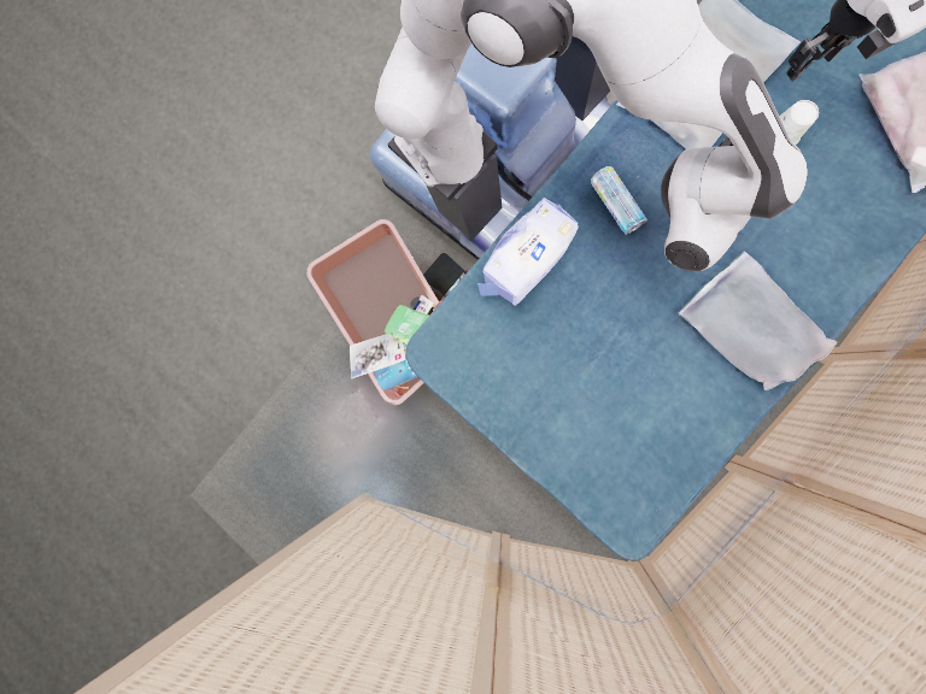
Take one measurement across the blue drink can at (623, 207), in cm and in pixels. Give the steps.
Real size ≈ 15.4 cm
Opposite edges: (598, 171), (637, 228)
Size in the image = sqrt((637 - 598)^2 + (228 - 171)^2) = 69 px
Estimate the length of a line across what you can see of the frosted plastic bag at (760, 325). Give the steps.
Real size ≈ 17.8 cm
Opposite edges: (727, 359), (789, 297)
Size in the image = sqrt((789 - 727)^2 + (359 - 297)^2) = 88 px
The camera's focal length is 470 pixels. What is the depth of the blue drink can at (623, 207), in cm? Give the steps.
Depth = focal length * real size / size in the image = 470 * 15.4 / 69 = 104.9 cm
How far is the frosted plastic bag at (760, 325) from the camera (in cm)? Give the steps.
Depth = focal length * real size / size in the image = 470 * 17.8 / 88 = 95.1 cm
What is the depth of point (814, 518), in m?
1.172
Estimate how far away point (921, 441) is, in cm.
107.0
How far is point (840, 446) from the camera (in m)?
1.278
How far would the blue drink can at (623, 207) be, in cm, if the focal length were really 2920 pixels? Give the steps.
Depth = focal length * real size / size in the image = 2920 * 15.4 / 69 = 651.7 cm
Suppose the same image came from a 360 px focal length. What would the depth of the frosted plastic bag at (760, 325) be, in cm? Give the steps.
Depth = focal length * real size / size in the image = 360 * 17.8 / 88 = 72.8 cm
